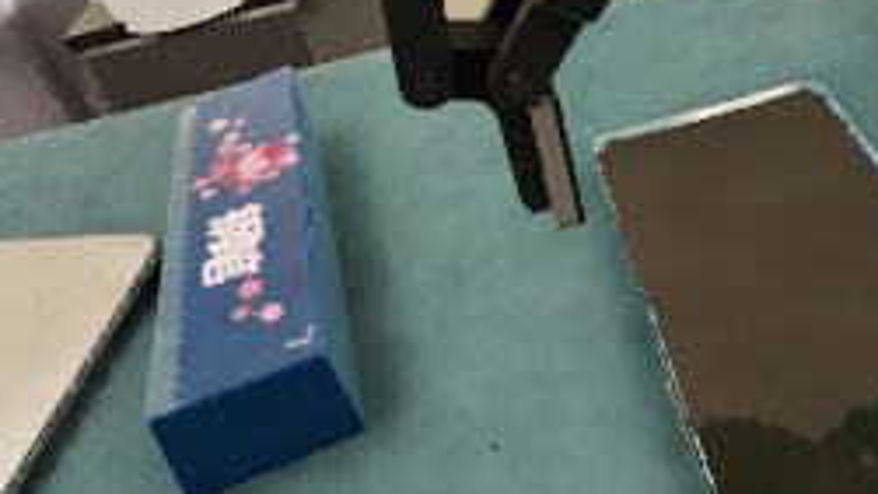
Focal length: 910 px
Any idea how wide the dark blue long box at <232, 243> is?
About 5.8 centimetres.
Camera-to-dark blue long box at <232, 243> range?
About 28.6 centimetres.
